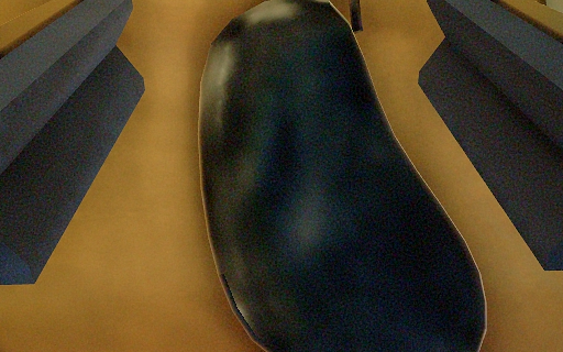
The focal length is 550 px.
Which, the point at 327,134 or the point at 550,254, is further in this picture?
the point at 327,134

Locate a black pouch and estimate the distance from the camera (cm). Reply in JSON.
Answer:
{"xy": [311, 201], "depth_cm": 11.0}

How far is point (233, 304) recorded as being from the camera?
115 millimetres

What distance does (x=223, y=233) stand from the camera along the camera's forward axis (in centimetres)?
11.2

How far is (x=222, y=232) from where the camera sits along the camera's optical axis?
0.369 ft

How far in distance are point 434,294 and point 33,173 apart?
7.8 centimetres

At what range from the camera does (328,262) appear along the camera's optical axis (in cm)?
11.0

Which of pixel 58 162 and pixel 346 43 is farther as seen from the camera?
pixel 346 43

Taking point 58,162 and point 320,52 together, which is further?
point 320,52

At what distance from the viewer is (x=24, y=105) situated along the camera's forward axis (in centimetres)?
6.0

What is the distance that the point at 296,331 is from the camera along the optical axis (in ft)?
0.368

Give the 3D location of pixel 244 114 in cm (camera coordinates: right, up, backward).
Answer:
(-0.7, 1.2, -11.2)

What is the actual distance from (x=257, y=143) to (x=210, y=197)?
0.049ft

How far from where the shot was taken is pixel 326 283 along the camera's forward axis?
0.362 ft

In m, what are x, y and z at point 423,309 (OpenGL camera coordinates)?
(0.028, -0.026, -0.109)

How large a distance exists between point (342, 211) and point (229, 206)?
2.3 centimetres

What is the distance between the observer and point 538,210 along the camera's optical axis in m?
0.064
